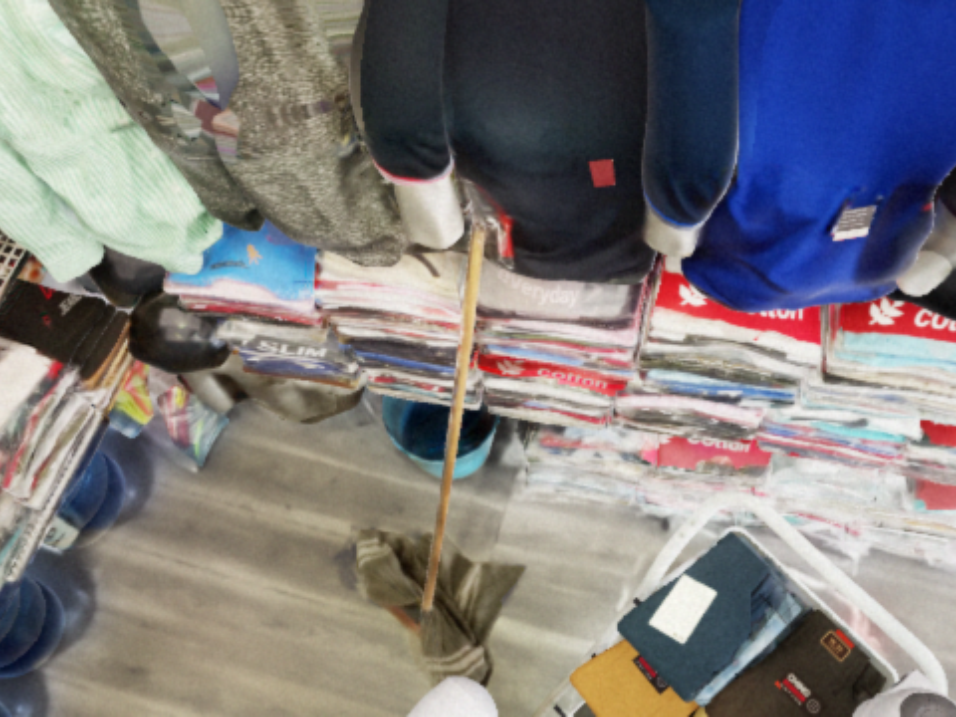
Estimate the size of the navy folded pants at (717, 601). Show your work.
Real span ≈ 27.0 cm
Edges: (651, 664), (760, 561)
Span in pixels = √((760 - 651)² + (664 - 561)²) = 150 px
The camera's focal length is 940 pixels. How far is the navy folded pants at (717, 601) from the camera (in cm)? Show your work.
Depth = focal length × real span / span in pixels = 940 × 27.0 / 150 = 169.2 cm
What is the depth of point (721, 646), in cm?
161.7
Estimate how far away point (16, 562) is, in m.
1.95
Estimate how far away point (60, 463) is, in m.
1.98
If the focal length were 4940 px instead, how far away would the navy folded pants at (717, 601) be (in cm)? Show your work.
Depth = focal length × real span / span in pixels = 4940 × 27.0 / 150 = 889.2 cm
